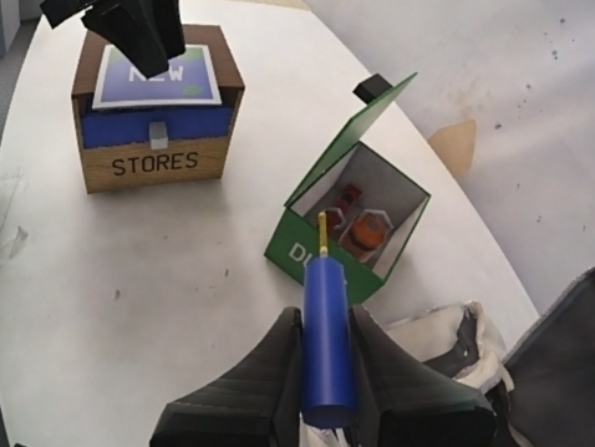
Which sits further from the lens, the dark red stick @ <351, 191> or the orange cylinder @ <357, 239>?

The dark red stick

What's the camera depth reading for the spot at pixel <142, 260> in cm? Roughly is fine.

34 centimetres

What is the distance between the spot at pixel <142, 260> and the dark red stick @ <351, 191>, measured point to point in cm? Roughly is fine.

28 centimetres

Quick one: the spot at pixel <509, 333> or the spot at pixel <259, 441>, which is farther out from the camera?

The spot at pixel <509, 333>

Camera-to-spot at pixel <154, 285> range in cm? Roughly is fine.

33 centimetres

